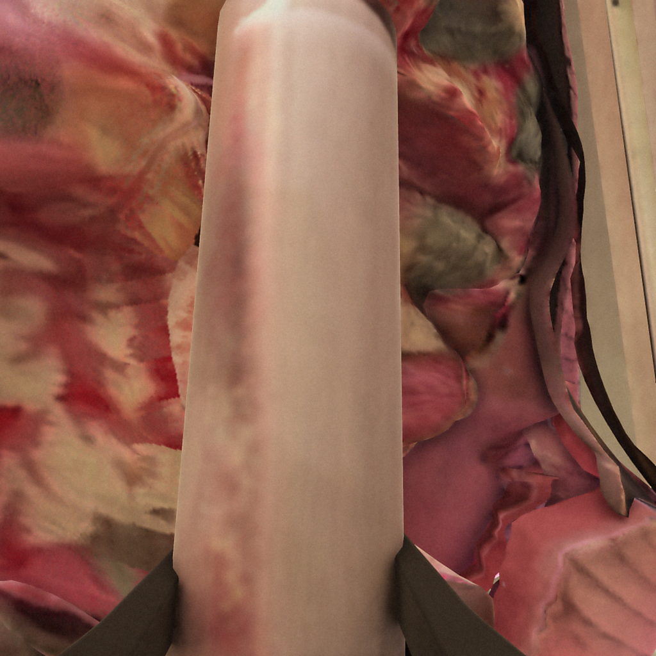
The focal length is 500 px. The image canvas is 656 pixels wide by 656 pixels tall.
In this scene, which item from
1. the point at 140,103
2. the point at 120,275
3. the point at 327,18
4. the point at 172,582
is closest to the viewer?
the point at 172,582

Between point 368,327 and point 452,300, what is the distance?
114 millimetres

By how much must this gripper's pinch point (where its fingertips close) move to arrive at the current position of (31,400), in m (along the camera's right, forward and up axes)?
(-0.087, 0.053, 0.024)

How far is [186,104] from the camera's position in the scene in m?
0.145

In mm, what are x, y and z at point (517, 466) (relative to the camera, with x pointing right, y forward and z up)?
(76, 200, -55)

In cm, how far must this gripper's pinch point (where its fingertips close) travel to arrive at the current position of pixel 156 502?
6.8

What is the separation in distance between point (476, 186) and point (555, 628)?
14.4 centimetres

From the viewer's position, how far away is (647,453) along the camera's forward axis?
0.754ft

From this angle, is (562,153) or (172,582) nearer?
(172,582)

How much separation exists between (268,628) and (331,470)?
0.024 metres

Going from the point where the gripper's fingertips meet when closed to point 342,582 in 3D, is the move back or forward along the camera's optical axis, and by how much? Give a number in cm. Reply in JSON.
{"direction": "back", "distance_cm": 2.8}

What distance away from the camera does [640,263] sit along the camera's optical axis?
221 millimetres

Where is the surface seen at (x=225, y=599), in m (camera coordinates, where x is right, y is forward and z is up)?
(-0.016, 0.076, -0.041)

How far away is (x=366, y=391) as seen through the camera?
0.289 ft

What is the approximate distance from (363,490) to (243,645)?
0.029 metres

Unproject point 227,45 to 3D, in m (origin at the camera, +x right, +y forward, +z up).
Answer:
(-0.022, 0.109, 0.062)

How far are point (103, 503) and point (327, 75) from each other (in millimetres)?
142

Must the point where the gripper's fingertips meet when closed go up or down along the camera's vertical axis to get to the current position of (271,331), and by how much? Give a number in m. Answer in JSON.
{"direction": "up", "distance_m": 0.046}

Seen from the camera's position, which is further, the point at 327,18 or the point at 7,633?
the point at 7,633

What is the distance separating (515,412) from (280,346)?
0.422ft

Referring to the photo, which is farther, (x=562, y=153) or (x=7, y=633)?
(x=562, y=153)

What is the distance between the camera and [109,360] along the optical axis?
0.161m

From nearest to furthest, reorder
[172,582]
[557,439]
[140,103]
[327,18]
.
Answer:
1. [172,582]
2. [327,18]
3. [140,103]
4. [557,439]

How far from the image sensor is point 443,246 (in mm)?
186

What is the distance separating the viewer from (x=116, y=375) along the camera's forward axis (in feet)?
0.524

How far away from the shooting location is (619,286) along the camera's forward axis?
0.766 feet

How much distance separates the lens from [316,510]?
0.260 ft
